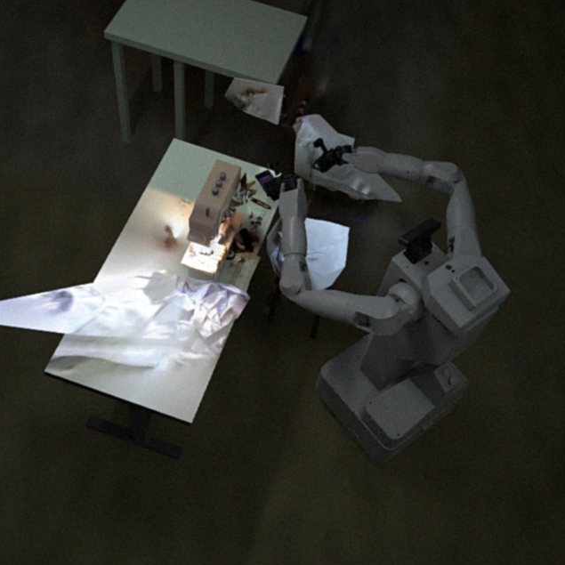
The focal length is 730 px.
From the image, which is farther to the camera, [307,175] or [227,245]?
[307,175]

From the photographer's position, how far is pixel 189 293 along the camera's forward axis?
9.583 ft

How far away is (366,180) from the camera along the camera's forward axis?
3.88 m

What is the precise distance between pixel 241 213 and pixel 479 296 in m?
1.09

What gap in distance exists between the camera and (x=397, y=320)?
265.8 cm

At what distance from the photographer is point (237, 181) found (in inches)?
114.97

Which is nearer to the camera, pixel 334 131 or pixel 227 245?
pixel 227 245

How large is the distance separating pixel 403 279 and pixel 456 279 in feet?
0.84

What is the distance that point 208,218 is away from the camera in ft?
9.01

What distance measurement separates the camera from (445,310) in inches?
99.04

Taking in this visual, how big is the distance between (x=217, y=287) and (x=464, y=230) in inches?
39.47

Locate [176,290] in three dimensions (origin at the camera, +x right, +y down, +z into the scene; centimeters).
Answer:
(-42.3, 3.2, 290.5)

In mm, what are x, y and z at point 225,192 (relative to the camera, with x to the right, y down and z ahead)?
(-220, -347, 2821)

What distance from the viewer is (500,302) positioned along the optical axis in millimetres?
2619

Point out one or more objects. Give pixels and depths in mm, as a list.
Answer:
- sewing machine (219,188): 2827 mm
- white fabric (211,315): 2865 mm

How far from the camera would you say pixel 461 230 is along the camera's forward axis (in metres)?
2.88

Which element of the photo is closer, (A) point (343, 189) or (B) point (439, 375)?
(B) point (439, 375)

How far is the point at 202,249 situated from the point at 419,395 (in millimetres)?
1108
